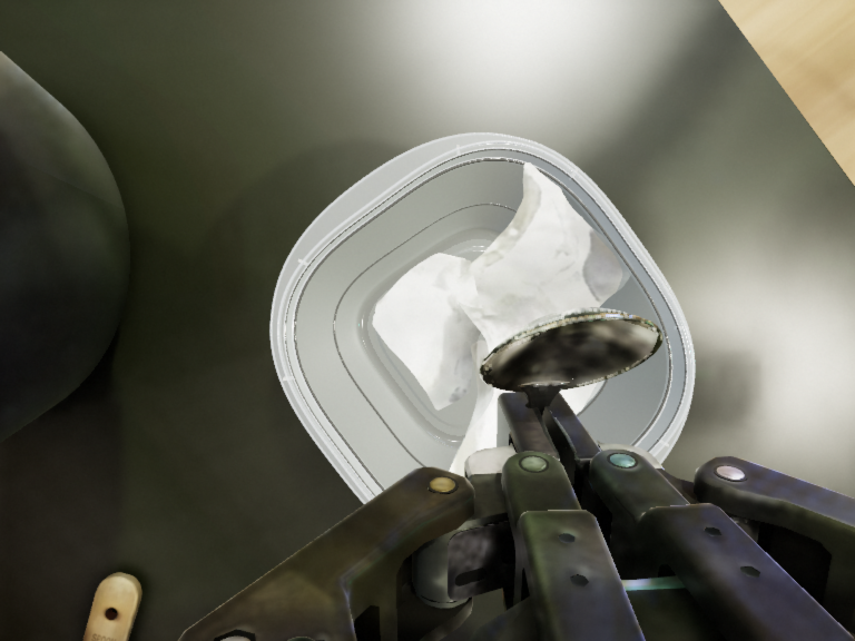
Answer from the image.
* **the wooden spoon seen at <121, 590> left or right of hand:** Left.
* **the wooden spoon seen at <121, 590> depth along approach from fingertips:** 15.1 cm.
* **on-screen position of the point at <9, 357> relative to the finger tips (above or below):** Above.
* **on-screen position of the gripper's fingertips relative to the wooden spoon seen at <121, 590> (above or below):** Above.
